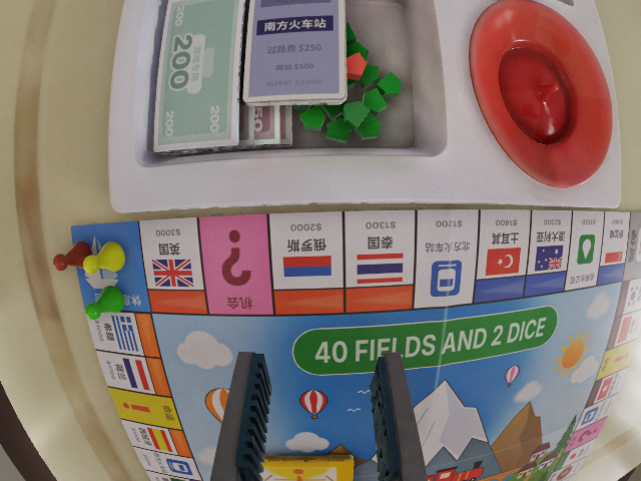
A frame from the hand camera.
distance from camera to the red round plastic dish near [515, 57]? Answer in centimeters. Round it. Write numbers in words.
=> thirteen centimetres
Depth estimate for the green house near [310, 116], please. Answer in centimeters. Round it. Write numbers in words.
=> thirteen centimetres
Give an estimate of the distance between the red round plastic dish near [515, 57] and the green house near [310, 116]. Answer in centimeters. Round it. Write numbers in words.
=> twelve centimetres
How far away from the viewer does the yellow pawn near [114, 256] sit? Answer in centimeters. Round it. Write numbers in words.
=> fifteen centimetres
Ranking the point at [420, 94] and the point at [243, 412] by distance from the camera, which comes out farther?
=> the point at [420, 94]
